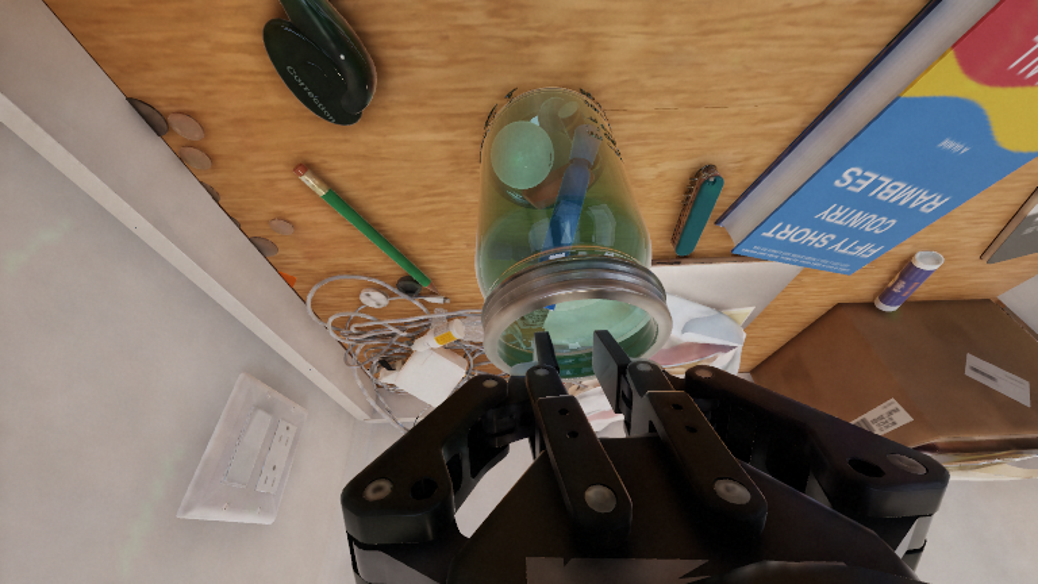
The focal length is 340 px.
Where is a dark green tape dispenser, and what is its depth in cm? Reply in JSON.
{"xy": [349, 83], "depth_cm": 20.4}
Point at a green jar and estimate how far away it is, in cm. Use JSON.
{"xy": [548, 198], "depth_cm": 15.1}
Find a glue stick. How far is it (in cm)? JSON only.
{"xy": [918, 266], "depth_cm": 37.1}
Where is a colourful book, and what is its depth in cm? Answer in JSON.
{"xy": [949, 77], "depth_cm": 19.9}
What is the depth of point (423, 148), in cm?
25.7
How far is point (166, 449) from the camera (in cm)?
25.4
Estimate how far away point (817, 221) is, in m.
0.284
